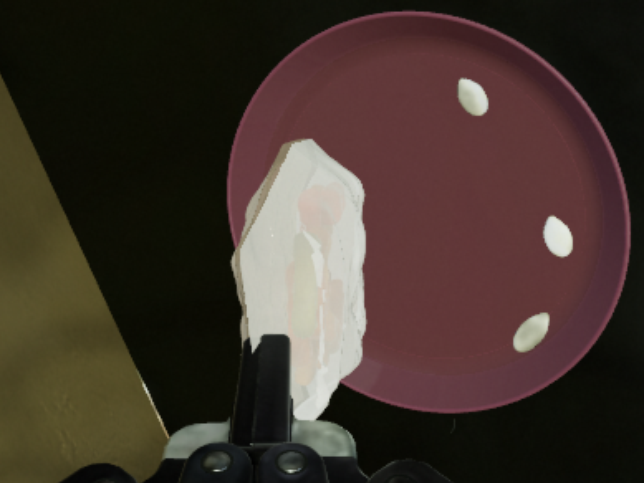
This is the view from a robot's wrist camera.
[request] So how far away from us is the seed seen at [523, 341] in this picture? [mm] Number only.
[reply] 316
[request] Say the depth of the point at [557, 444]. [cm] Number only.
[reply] 33.3
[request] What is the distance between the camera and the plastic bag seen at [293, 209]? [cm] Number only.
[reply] 16.9
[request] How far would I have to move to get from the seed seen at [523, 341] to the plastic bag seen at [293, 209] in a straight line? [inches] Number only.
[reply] 7.3
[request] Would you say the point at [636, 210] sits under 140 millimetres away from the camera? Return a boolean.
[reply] False
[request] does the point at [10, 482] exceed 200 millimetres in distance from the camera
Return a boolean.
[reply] True
